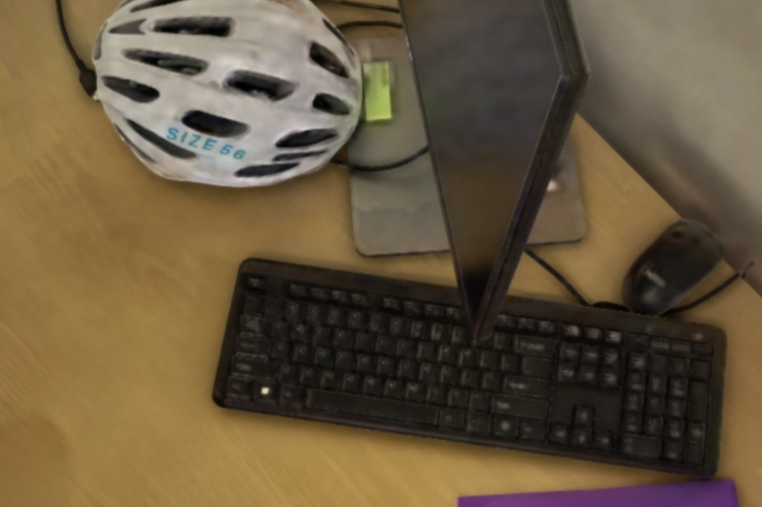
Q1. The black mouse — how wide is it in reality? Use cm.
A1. 5.9 cm.

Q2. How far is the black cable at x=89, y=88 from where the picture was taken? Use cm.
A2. 108.6 cm.

